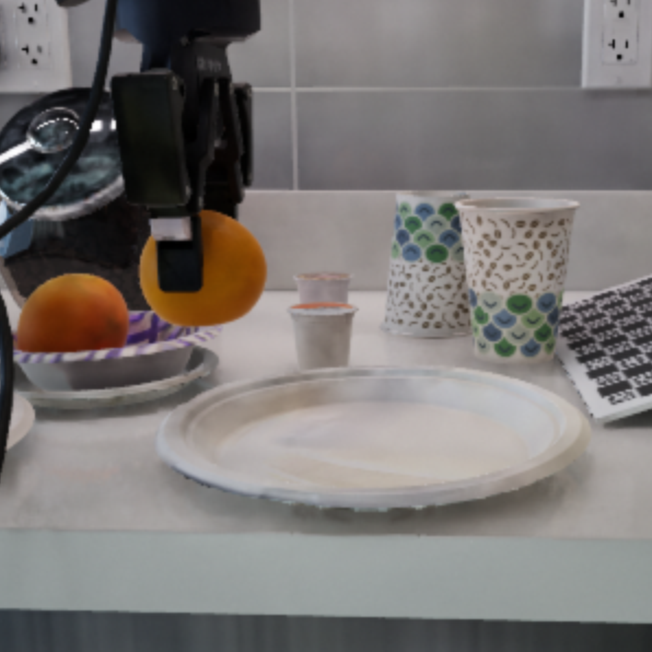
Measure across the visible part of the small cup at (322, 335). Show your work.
True size ≈ 4.0 cm
Edges: (293, 335), (351, 335)
Size in pixels = 351 - 293 = 58 px
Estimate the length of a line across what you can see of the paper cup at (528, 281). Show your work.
True size ≈ 6.9 cm
Edges: (466, 281), (564, 281)
Size in pixels = 564 - 466 = 98 px
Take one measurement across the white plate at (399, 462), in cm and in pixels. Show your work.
True size ≈ 21.4 cm
Edges: (153, 438), (590, 438)
Size in pixels = 590 - 153 = 437 px
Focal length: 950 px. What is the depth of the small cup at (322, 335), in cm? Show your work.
Distance from the camera = focal length * true size / size in pixels = 950 * 4.0 / 58 = 65.5 cm
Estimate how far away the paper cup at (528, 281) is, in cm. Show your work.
Distance from the camera = focal length * true size / size in pixels = 950 * 6.9 / 98 = 66.9 cm
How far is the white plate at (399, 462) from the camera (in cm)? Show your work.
Distance from the camera = focal length * true size / size in pixels = 950 * 21.4 / 437 = 46.5 cm
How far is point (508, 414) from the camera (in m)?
0.54
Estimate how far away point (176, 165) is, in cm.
42.4
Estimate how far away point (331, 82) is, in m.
0.95
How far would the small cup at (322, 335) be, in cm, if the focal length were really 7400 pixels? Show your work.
Distance from the camera = focal length * true size / size in pixels = 7400 * 4.0 / 58 = 510.3 cm
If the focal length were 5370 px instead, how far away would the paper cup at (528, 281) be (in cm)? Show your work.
Distance from the camera = focal length * true size / size in pixels = 5370 * 6.9 / 98 = 378.1 cm
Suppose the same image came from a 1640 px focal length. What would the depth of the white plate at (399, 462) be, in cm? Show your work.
Distance from the camera = focal length * true size / size in pixels = 1640 * 21.4 / 437 = 80.3 cm
